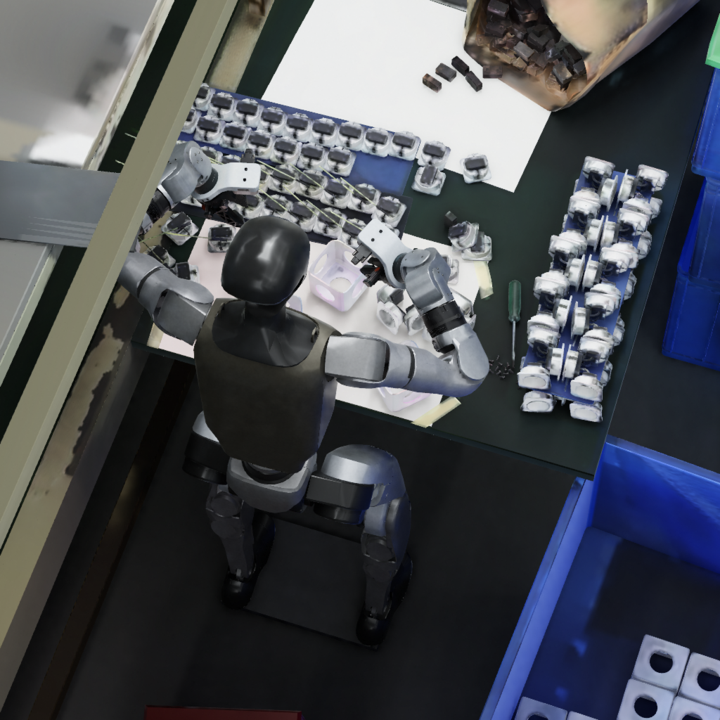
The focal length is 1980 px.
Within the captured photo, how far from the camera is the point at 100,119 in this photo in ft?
9.869

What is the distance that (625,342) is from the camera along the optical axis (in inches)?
129.03

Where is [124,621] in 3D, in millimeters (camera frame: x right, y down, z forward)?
(-460, 511, 3864)

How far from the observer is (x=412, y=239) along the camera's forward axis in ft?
11.076

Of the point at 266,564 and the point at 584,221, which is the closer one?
the point at 584,221

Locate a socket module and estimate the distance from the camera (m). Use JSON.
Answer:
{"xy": [628, 221], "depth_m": 3.271}

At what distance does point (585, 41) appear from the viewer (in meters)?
3.339

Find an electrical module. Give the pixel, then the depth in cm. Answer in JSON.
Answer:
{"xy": [374, 138], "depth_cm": 343.5}

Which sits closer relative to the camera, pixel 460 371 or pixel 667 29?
pixel 460 371

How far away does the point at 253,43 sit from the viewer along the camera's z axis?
3.569m

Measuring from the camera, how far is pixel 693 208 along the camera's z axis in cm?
425.7

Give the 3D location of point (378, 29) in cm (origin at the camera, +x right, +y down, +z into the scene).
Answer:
(3.4, -59.9, 357.7)

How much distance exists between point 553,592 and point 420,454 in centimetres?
71.3

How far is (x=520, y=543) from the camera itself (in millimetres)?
3917

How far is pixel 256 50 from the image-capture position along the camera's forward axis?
11.693ft

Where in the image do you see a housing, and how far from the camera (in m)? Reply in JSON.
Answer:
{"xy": [529, 704], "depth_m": 3.332}

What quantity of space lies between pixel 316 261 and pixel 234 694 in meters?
0.968

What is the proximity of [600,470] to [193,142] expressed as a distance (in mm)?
883

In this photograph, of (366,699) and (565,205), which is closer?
(565,205)

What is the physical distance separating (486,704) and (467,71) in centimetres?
114.3
